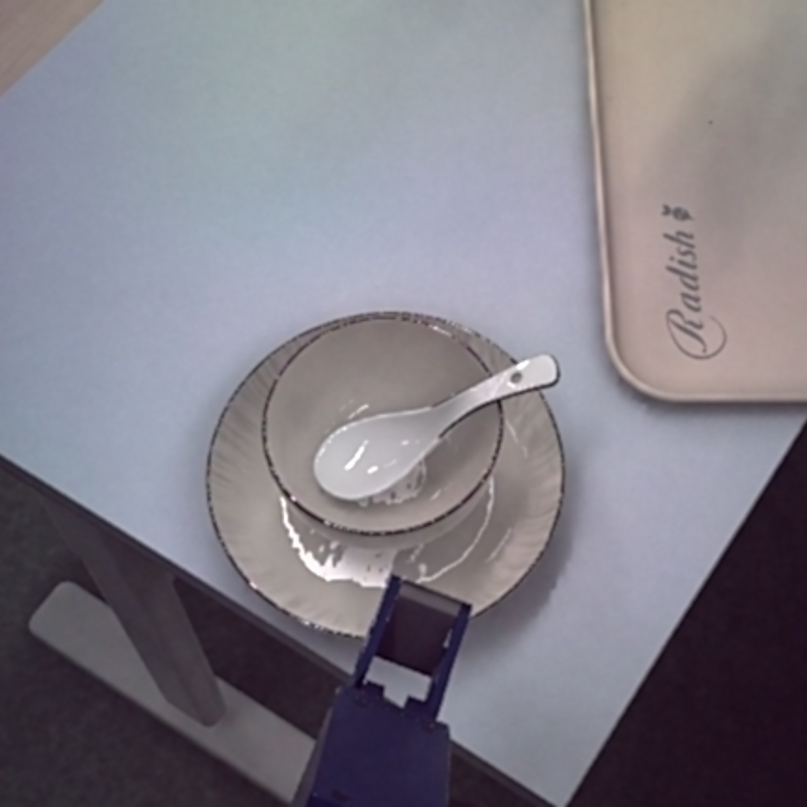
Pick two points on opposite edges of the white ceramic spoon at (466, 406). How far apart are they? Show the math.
Real size ~ 13.6 cm
Opposite edges: (317, 481), (556, 362)
Apparent size = sqrt((556 - 317)**2 + (481 - 362)**2) = 267 px
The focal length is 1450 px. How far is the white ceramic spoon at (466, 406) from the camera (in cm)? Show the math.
Depth = focal length * real size / apparent size = 1450 * 13.6 / 267 = 73.9 cm
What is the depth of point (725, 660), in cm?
142.2
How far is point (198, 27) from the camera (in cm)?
89.1
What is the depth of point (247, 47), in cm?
88.5
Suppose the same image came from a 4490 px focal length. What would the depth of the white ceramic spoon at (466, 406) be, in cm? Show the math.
Depth = focal length * real size / apparent size = 4490 * 13.6 / 267 = 228.7 cm
